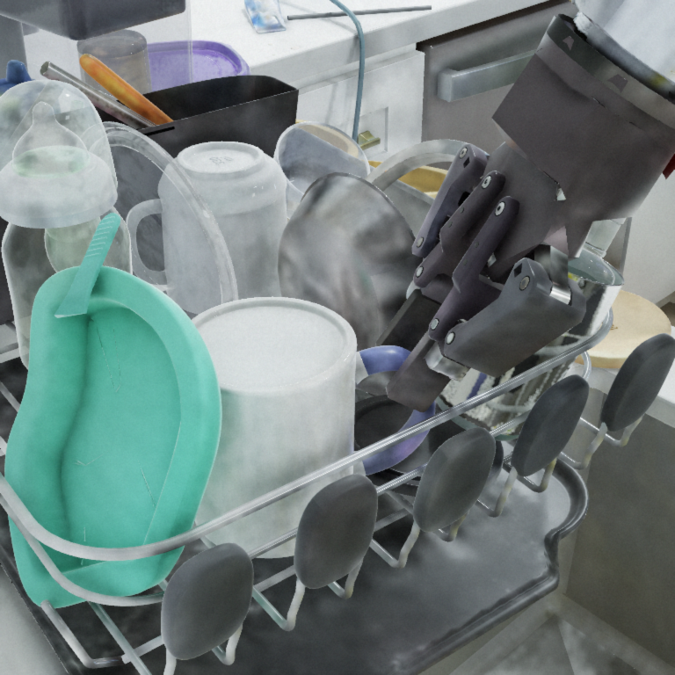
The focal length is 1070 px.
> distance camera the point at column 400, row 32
141.8 centimeters
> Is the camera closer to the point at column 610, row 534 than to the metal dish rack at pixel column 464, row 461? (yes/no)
no
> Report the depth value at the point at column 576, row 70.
40.7 centimeters
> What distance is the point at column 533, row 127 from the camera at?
42.3 centimeters
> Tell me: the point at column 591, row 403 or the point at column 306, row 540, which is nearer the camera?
the point at column 306, row 540
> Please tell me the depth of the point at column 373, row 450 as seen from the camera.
46.3 centimeters
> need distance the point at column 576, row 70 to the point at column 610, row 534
46.8 centimeters
